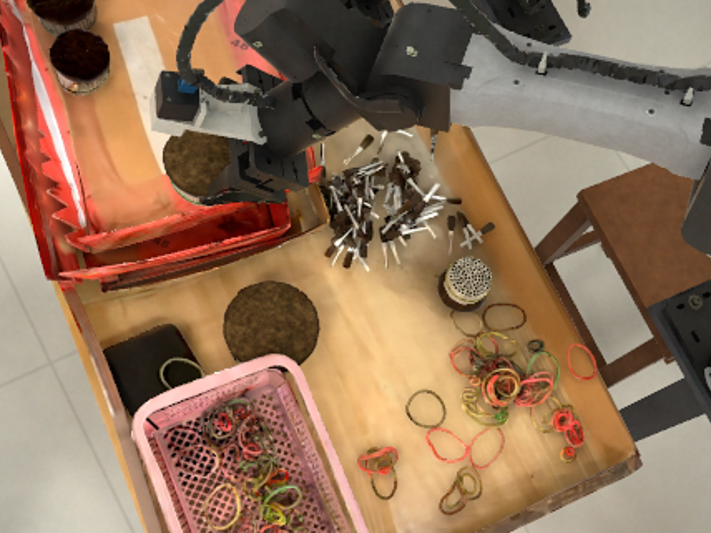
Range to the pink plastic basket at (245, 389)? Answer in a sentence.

It's about 87.2 cm away.

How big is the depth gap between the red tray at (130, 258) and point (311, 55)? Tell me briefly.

21.0 cm behind.

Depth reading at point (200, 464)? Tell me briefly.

Roughly 86.1 cm.

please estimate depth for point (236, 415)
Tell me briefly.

Approximately 87.5 cm.

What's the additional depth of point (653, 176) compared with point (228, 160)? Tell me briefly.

62.7 cm.

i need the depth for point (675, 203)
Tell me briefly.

143.0 cm or so.

